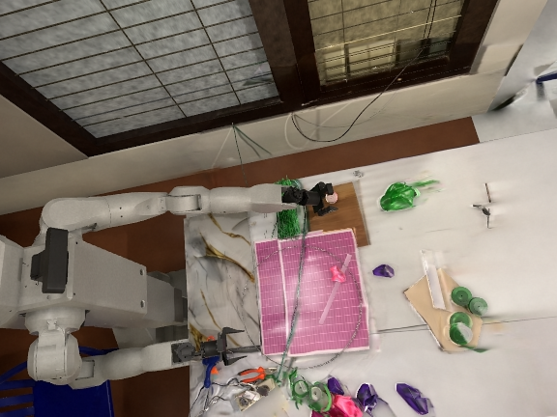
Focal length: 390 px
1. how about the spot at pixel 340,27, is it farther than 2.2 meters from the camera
no
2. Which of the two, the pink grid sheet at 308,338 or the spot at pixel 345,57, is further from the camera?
spot at pixel 345,57
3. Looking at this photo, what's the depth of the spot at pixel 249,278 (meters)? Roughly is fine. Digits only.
1.7
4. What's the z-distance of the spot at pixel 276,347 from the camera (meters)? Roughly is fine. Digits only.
1.5
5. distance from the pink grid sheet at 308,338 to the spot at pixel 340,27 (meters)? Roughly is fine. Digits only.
1.4
